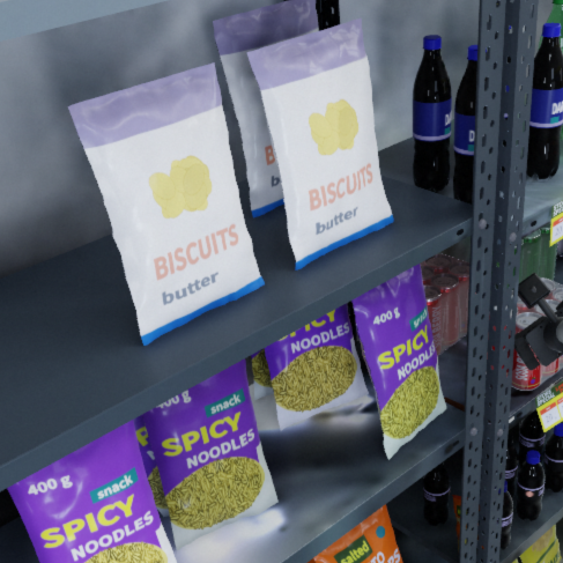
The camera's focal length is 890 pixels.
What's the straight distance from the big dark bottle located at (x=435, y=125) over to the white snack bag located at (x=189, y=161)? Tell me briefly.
Straight line: 0.52 m.
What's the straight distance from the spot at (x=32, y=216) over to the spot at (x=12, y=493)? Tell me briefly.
Straight line: 0.39 m.
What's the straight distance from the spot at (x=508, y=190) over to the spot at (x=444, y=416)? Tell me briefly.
Straight line: 0.41 m.
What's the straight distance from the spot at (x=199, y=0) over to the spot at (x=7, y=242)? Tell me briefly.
Straight line: 0.44 m.
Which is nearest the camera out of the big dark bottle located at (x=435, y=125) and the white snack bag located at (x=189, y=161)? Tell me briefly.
the white snack bag
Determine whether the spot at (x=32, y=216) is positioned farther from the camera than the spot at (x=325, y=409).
nope
